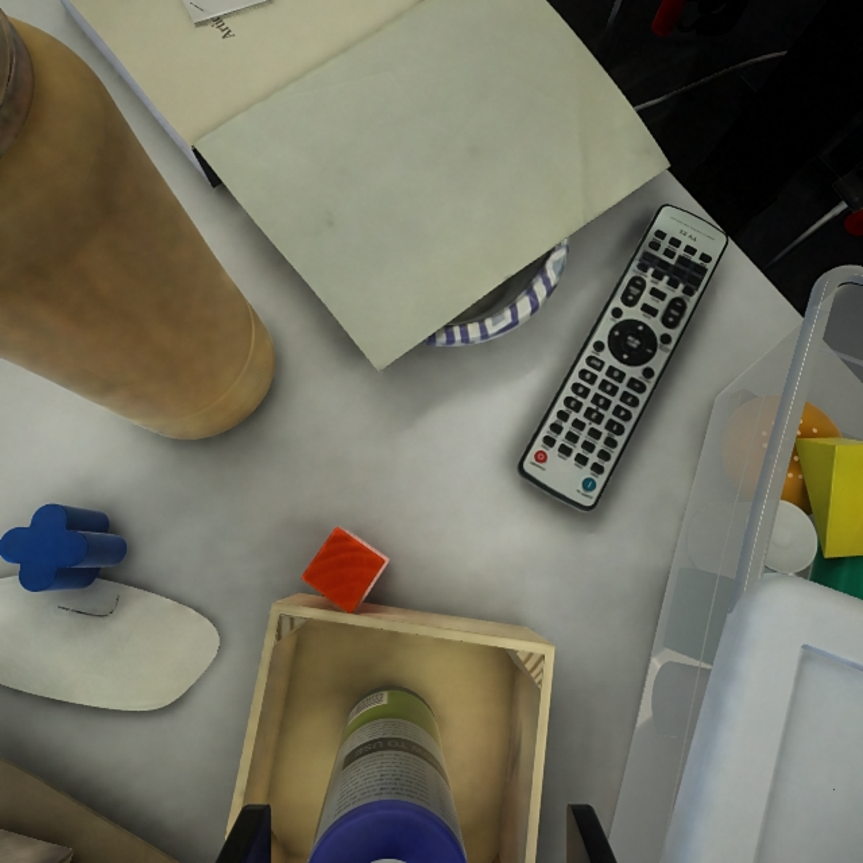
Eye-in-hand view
Q: How far must I push the gripper forward so the fingertips line up with the red block @ (337, 560)? Answer in centimeters. Number only.
A: 10
Q: Seen from my wrist camera, is the cream open book @ (475, 180) above or below my line, and how far? Answer in centimeters. Number only. Positive means down.
A: -26
Q: Lateral offset, tool tip to the red block @ (337, 560)? Answer in centimeters. Number only. Count left as positive.
A: +4
Q: Gripper-frame vertical error to the water bottle @ (104, 302)? Answer in centimeters. Number only. Positive means down.
A: -15
Q: What's the straight-line gap from fingertip to the blue block @ (74, 557)? Answer in centimeters. Number only.
A: 21
